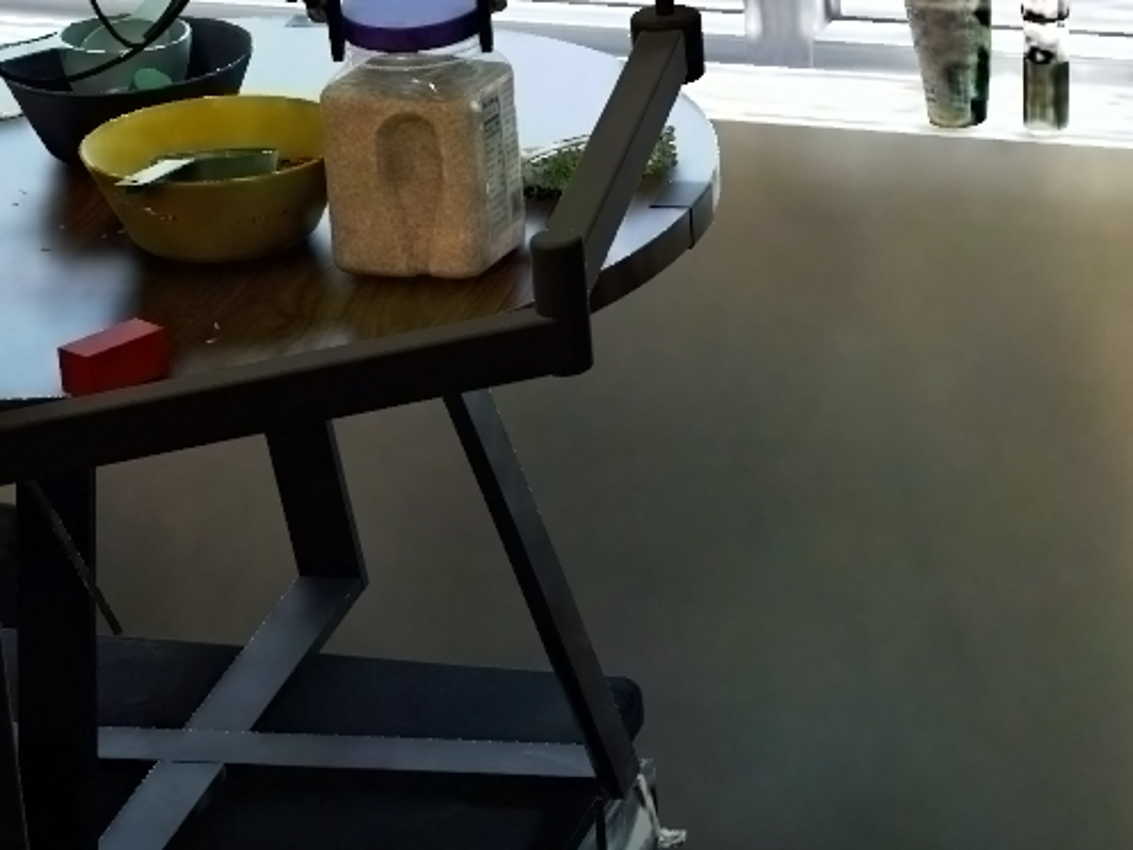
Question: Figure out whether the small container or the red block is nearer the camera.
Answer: The red block is closest.

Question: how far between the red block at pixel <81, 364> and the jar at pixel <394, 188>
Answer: They're about 0.25 metres apart.

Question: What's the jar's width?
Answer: Just about 0.12 metres.

